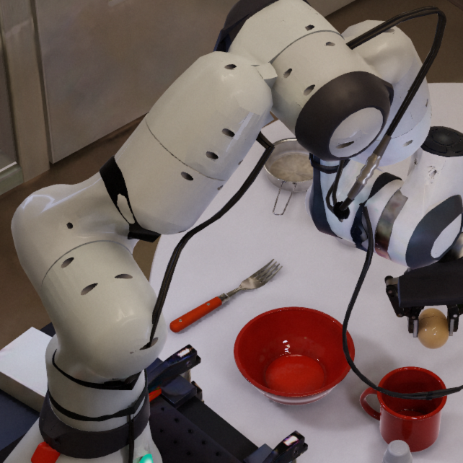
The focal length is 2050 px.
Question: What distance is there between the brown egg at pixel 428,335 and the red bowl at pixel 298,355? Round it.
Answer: about 0.2 metres

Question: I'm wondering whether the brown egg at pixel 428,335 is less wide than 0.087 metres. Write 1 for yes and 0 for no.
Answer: 1

